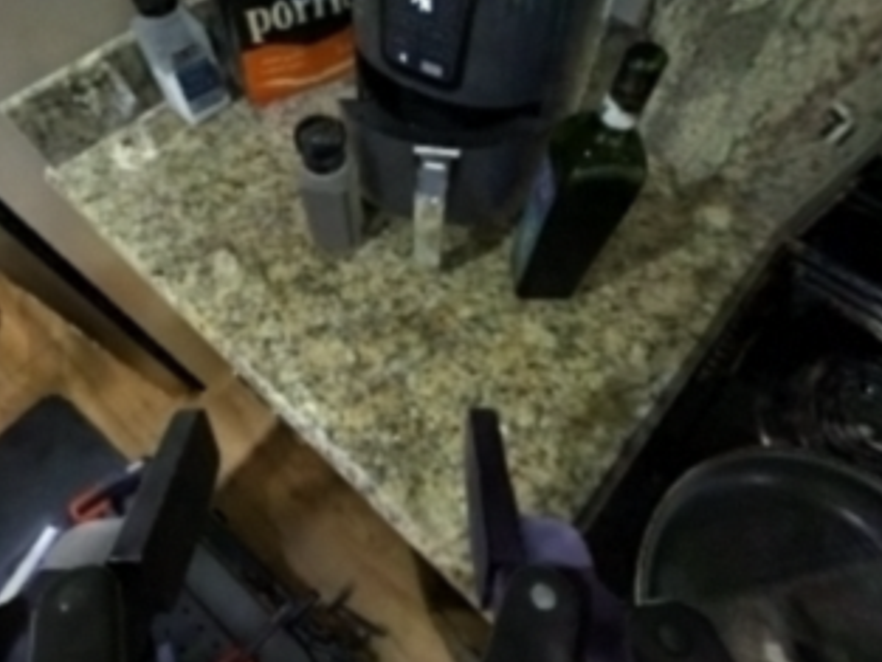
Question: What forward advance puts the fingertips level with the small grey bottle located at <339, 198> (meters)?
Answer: 0.428

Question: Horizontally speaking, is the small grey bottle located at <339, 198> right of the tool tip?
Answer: No.

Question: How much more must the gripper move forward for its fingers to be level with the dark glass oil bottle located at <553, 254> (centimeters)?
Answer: 36.2

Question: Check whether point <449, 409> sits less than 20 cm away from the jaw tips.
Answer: No.

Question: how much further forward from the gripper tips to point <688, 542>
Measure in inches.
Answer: 5.6

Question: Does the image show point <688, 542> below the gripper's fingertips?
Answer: Yes.

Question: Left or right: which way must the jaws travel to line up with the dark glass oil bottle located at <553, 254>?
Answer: right

